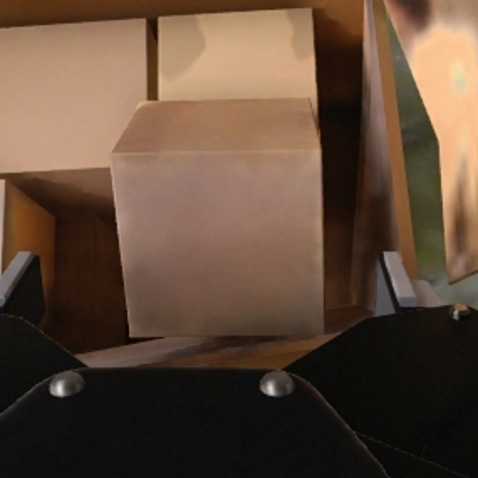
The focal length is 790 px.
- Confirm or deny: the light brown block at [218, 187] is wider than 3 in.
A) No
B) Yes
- A) No
